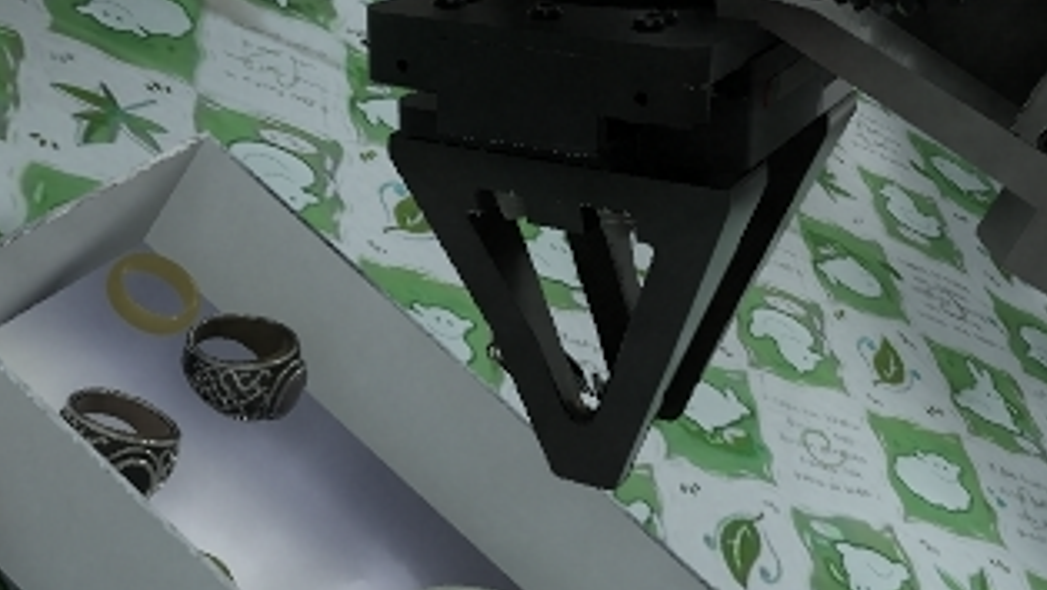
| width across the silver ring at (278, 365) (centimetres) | 3.0 |
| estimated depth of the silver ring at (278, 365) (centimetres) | 36.2 |
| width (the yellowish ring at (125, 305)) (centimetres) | 2.2 |
